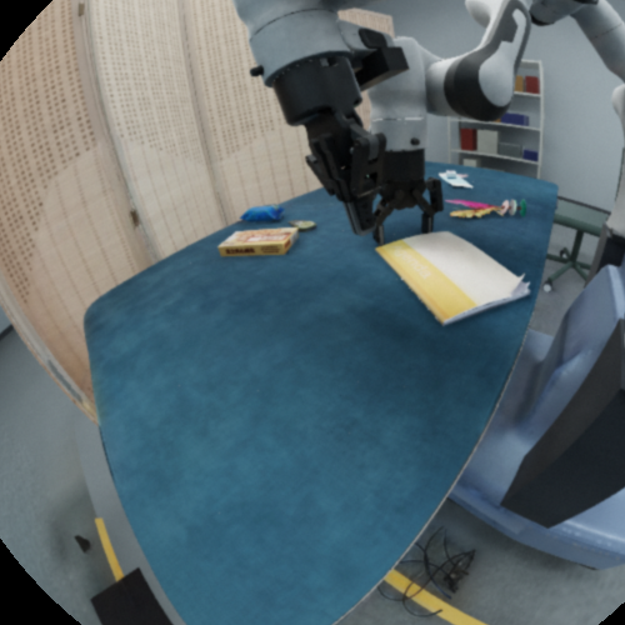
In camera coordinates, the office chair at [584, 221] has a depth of 1019 millimeters.
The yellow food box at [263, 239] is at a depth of 528 millimeters.
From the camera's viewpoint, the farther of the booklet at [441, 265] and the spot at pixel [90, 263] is the spot at pixel [90, 263].
